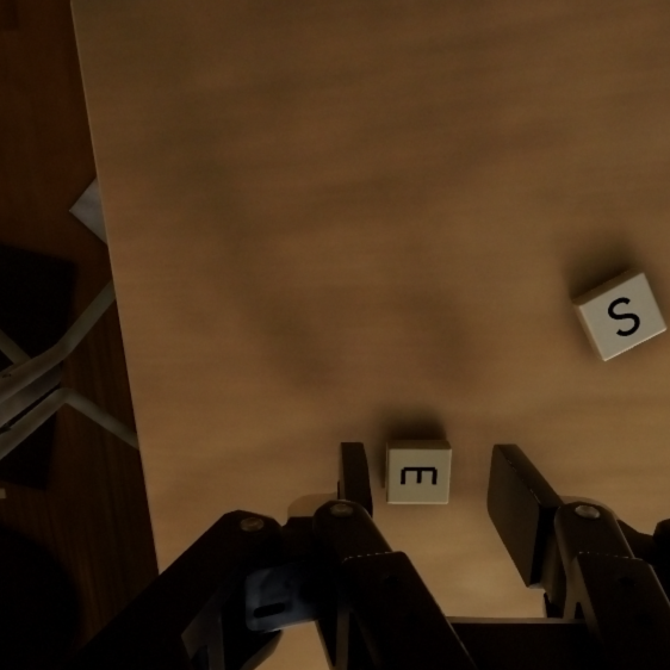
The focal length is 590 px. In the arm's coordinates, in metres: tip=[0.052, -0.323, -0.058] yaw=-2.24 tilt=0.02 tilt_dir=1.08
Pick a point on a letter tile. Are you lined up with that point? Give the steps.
Letter tile: at (422, 479)
Spot straight below the gripper: (421, 462)
Gap right in the image ~ 0.001 m
Gap up in the image ~ -0.006 m
Image right, in the arm's axes = (cos(yaw), sin(yaw)) = (cos(-2.24), sin(-2.24)) = (-0.620, -0.784)
Image up, in the arm's axes = (-sin(yaw), cos(yaw)) = (0.784, -0.620)
Move = gap right * image right + gap up * image up = 0.001 * (-0.620, -0.784) + (-0.006) * (0.784, -0.620) = (-0.005, 0.003) m
Goal = tip + move = (0.052, -0.323) + (-0.005, 0.003) = (0.047, -0.320) m
Distance to move = sqrt((-0.005)**2 + 0.003**2) = 0.006 m
Lined up (within 0.02 m)? 0.006 < 0.02, so yes
